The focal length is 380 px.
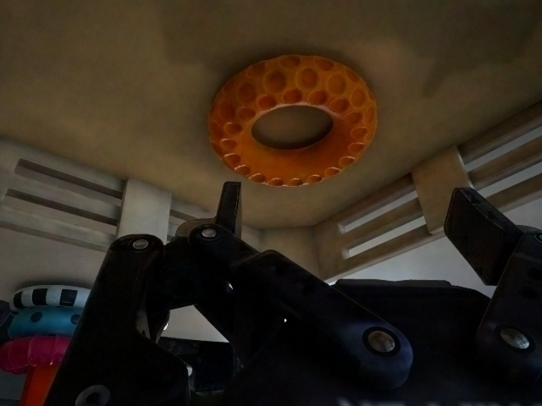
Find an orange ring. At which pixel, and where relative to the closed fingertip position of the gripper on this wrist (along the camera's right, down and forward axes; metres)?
(281, 80), offset (-0.026, -0.048, -0.002)

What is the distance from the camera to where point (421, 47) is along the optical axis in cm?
17.9

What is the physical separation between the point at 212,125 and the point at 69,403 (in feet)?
0.49

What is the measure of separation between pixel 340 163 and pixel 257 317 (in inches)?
5.35

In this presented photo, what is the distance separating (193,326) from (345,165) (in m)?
0.45

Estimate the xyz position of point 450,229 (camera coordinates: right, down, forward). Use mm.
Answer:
(74, 11, 158)

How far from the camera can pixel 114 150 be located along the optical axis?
0.23m

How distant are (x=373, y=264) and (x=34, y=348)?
0.33m

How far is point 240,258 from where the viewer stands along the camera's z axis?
0.10 m

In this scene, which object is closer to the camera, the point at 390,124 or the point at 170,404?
the point at 170,404

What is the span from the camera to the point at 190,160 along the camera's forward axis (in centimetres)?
24.1

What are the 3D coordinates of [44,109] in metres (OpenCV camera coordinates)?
(-0.118, -0.049, 0.200)

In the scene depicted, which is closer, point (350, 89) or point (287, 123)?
point (350, 89)

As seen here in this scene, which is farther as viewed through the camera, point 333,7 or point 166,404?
point 333,7

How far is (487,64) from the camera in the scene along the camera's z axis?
0.622 feet

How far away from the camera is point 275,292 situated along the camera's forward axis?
0.275 feet

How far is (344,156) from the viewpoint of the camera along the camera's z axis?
20.9cm

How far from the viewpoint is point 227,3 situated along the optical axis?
0.16 metres
